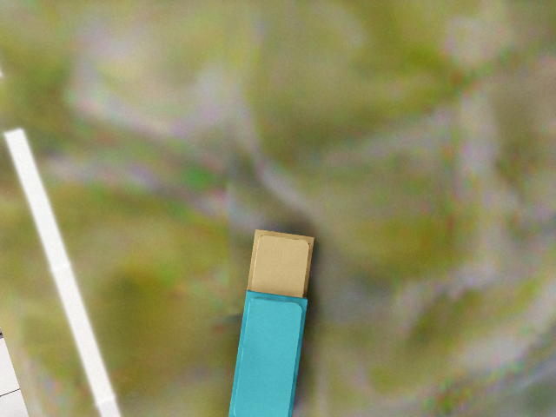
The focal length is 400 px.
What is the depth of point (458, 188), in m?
0.112
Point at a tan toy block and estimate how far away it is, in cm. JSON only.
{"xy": [270, 259], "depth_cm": 10.3}
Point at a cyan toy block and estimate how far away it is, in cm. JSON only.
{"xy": [279, 335], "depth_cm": 9.9}
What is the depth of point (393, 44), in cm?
11.3
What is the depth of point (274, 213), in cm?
10.9
